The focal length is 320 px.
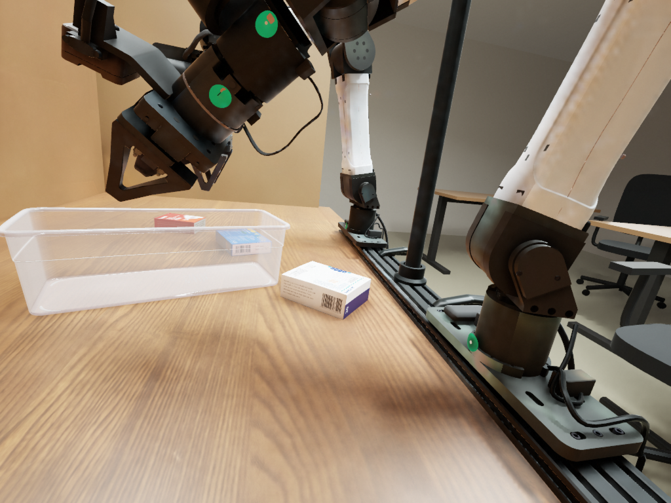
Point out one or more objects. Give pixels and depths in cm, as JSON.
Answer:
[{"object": "clear plastic container", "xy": [202, 257], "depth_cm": 42.2}]

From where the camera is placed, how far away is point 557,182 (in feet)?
0.761

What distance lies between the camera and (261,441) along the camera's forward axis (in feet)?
0.749

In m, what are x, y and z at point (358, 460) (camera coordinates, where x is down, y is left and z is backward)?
(0.147, -0.016, -0.223)

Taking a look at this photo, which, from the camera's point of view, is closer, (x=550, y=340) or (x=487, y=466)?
(x=487, y=466)

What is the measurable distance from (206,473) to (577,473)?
24.6 cm

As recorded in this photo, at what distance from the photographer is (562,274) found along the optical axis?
0.231m

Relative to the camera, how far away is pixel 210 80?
242 millimetres

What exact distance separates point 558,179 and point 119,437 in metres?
0.363

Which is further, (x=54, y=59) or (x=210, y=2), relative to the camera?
(x=54, y=59)

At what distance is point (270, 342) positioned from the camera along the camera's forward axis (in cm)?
34.8

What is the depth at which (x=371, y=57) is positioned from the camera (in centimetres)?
60.6

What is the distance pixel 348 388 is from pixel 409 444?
2.80 inches

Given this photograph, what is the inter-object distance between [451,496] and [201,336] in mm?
269

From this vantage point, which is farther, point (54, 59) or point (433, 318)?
point (54, 59)

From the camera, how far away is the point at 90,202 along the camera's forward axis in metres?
0.929

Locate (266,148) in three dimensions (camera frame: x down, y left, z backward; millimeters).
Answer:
(-388, 260, -1186)

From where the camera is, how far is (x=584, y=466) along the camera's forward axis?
21.4 cm
